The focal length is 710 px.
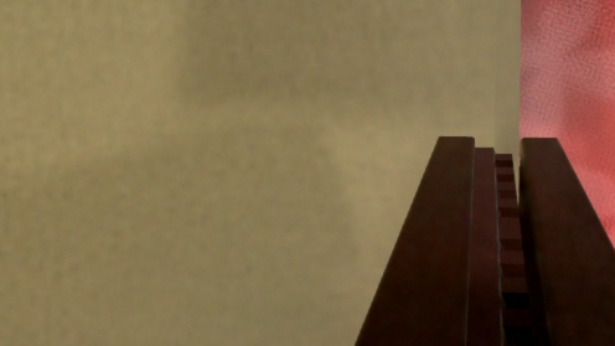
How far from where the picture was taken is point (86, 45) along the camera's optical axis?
136mm

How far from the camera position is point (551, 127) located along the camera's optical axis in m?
0.354

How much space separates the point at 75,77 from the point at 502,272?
0.349ft

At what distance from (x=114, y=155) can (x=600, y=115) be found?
285 mm

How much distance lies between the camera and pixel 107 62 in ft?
0.441

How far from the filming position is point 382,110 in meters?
0.116

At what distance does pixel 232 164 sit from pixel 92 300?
3.5 centimetres

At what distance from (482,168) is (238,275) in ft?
0.219

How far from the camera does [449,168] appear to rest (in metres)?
0.064

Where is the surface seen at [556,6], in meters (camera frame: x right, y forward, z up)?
(0.132, 0.358, 0.089)

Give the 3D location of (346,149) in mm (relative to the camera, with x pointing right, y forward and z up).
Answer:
(7, 118, 4)

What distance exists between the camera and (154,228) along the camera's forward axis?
0.423ft

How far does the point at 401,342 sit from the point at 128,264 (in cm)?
9.8

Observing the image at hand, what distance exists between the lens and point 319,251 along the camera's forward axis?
118mm

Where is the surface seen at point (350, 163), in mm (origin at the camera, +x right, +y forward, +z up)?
(7, 117, 2)

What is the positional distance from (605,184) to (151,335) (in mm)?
282

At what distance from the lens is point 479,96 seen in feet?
0.366

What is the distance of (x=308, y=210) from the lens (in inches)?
4.70
